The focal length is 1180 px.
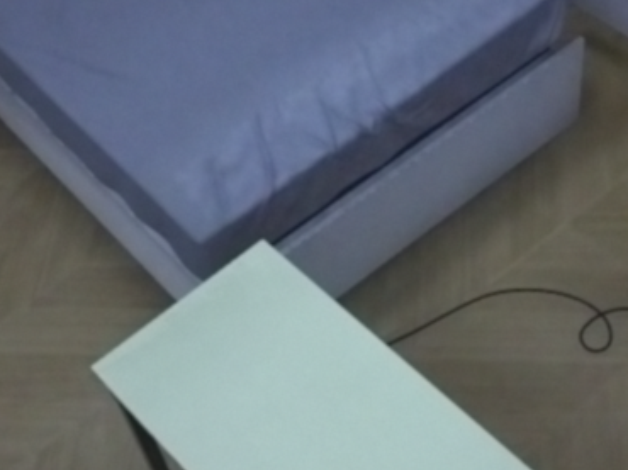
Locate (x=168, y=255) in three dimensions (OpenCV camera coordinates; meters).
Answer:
(-0.351, 0.049, 2.848)

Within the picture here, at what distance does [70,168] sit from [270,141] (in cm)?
70.9

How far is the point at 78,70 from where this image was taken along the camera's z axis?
2966 millimetres

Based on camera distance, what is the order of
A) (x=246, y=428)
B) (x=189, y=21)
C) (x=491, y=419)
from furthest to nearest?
(x=189, y=21) > (x=491, y=419) > (x=246, y=428)

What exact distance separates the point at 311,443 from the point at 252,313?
29.0 cm

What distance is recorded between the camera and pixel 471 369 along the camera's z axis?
2842 mm

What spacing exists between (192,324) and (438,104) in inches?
41.56

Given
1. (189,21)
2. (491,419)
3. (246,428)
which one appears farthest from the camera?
(189,21)

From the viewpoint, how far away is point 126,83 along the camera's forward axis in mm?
2918

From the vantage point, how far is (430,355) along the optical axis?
9.448 feet

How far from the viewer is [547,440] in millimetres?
2699

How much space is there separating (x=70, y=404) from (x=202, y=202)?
65.7 cm

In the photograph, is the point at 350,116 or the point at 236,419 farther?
the point at 350,116

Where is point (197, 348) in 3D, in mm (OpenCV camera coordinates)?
(-204, 199, 2061)

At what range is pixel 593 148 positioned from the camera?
3.232 meters

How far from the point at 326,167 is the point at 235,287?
2.210 feet

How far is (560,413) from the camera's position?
2739 mm

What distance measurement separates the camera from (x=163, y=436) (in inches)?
77.07

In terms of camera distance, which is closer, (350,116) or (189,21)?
(350,116)

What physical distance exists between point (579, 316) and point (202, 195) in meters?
0.980

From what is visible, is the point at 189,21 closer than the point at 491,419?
No

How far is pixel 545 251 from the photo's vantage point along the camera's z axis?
119.41 inches

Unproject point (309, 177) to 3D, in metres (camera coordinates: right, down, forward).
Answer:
(-0.010, -0.133, 2.716)
